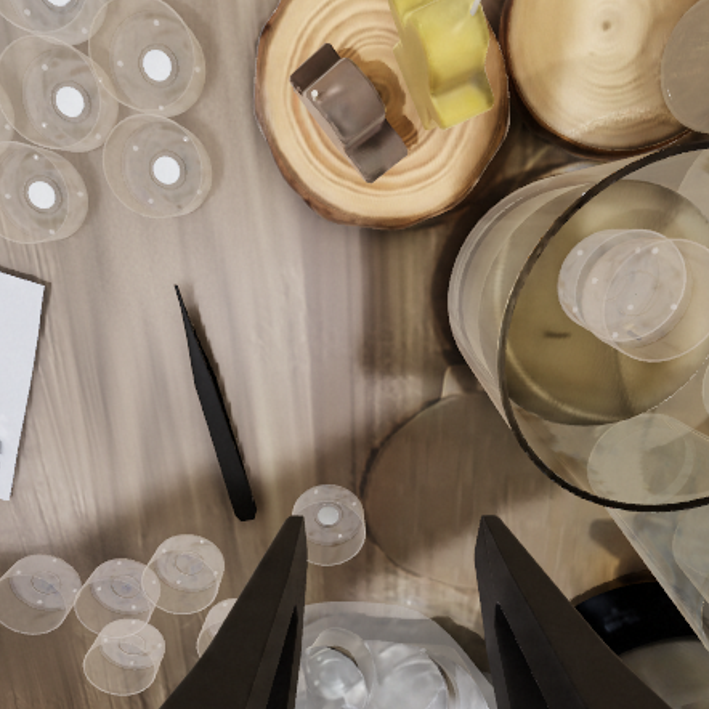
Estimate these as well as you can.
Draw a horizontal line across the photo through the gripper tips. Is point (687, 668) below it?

Yes.

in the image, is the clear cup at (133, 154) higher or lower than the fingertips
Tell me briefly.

The clear cup at (133, 154) is higher in the image.

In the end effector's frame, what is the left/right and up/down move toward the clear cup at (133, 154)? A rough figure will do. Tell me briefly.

Go 0.10 m left and 0.05 m up.

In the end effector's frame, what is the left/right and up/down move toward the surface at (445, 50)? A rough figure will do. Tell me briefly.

Go 0.02 m right and 0.09 m up.

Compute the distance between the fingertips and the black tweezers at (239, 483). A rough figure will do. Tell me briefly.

Around 0.15 m to the black tweezers.

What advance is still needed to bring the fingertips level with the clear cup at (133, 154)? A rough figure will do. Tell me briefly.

0.13 m ahead.

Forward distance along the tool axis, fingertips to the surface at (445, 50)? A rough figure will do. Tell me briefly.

About 0.09 m along the axis.

